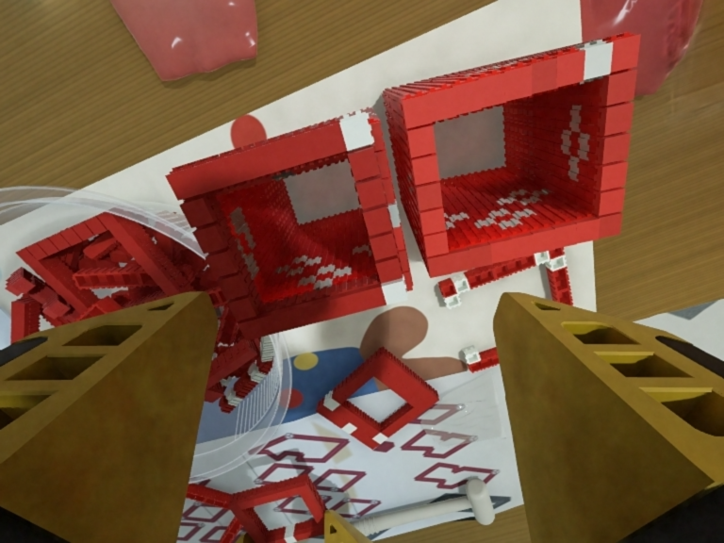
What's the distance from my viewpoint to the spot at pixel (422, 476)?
28.9 centimeters
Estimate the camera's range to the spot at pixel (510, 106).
15.9 centimeters
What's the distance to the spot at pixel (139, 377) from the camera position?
6.4 centimeters
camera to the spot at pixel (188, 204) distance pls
9.4 centimeters
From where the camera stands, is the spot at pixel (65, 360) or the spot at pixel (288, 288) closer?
the spot at pixel (65, 360)
